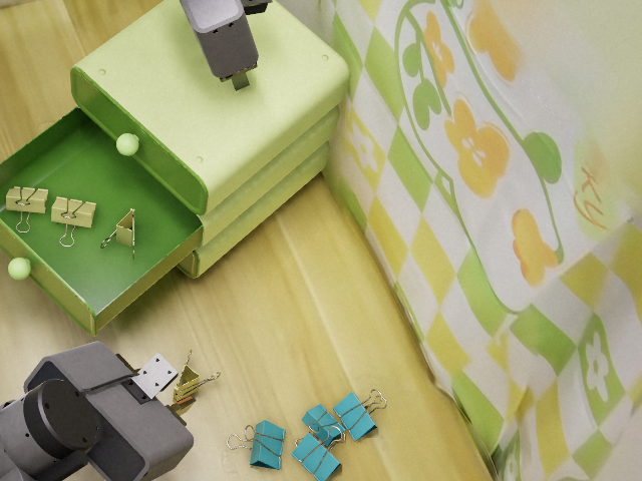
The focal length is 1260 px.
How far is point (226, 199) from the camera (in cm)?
127.8
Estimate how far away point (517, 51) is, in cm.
96.8
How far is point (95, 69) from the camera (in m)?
1.235
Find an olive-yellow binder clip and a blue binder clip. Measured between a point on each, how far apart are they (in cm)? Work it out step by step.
Olive-yellow binder clip: pixel (186, 387), depth: about 130.0 cm
Blue binder clip: pixel (356, 425), depth: about 132.8 cm
Offset in the image plane: about 18.2 cm
Depth offset = 132.8 - 130.0 = 2.8 cm
Straight-line distance = sqrt(offset in the image plane^2 + depth offset^2) = sqrt(18.2^2 + 2.8^2) = 18.4 cm
